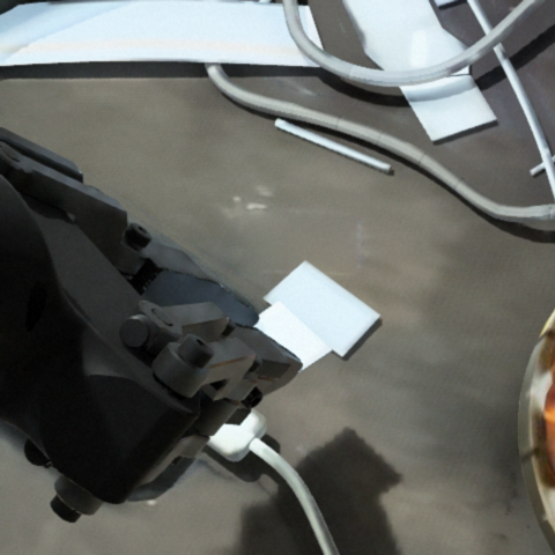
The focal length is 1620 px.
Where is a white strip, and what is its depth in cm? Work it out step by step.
Location: (457, 113)
Edge pixels: (416, 114), (480, 92)
Apparent size = sqrt((480 - 416)^2 + (114 - 92)^2) = 68 px
Actual size ≈ 2.3 cm
Depth = focal length * actual size / apparent size = 1620 * 2.3 / 68 = 54.8 cm
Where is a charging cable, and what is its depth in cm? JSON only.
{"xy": [230, 441], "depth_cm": 45.0}
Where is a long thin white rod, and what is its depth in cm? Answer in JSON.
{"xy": [547, 160], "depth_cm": 51.6}
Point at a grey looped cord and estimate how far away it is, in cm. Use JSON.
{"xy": [494, 208], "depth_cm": 50.2}
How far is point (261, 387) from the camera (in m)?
0.39
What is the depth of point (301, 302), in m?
0.49
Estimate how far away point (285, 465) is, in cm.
44.8
